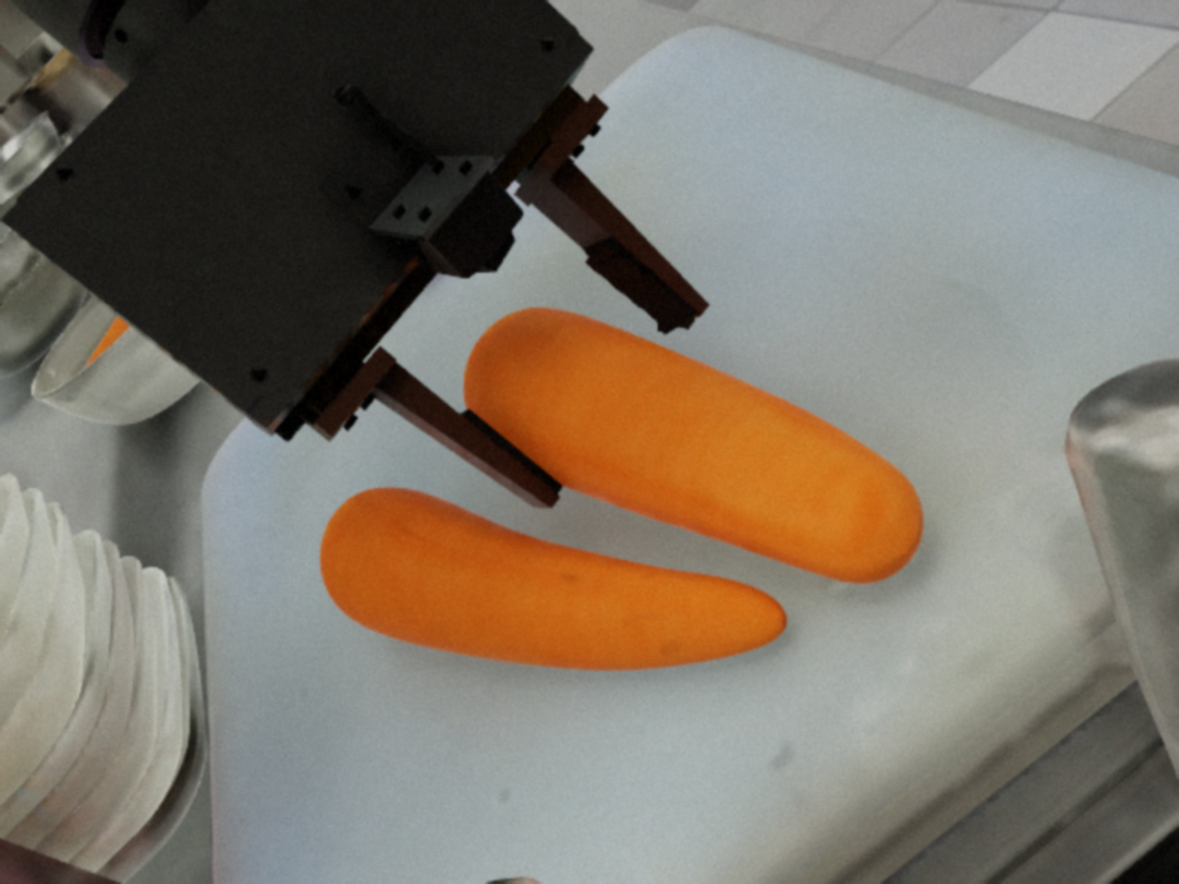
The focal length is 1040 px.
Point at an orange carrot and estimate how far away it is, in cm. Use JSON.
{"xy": [864, 520], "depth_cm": 22.8}
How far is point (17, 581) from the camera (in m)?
0.37
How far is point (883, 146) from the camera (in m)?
0.36
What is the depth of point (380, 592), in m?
0.31
